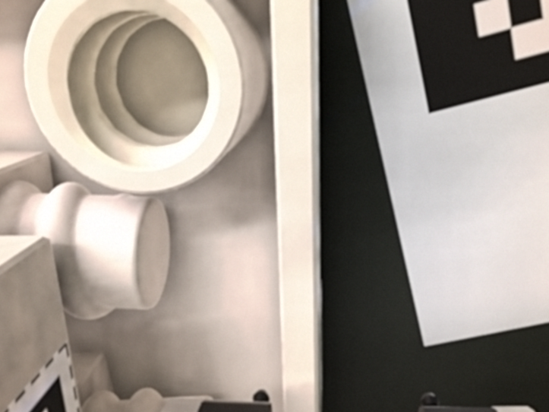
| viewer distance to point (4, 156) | 10.1 cm |
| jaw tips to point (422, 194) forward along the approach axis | 4.3 cm |
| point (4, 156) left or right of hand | left |
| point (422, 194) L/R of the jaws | right |
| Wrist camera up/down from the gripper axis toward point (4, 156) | up |
